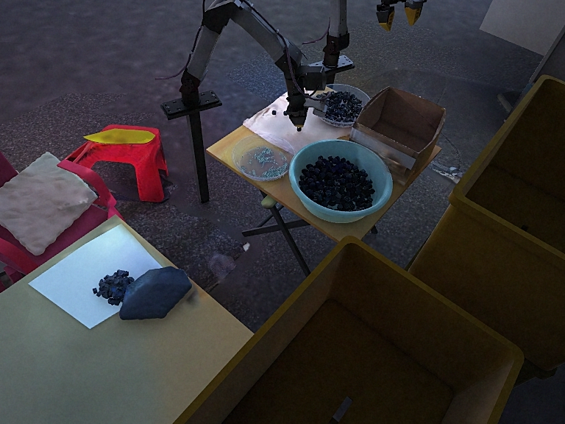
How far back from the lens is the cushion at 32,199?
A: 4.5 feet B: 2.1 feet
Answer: A: 4.5 feet
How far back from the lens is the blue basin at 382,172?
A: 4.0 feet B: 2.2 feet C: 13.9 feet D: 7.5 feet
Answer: A: 4.0 feet
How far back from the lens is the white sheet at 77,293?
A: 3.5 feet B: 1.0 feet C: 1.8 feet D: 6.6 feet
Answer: A: 3.5 feet
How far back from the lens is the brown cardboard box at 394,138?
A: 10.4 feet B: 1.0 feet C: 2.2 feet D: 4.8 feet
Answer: D: 4.8 feet
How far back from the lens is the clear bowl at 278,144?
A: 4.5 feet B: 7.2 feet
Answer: A: 4.5 feet
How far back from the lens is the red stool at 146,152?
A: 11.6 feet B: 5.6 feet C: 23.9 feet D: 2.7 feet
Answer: B: 5.6 feet
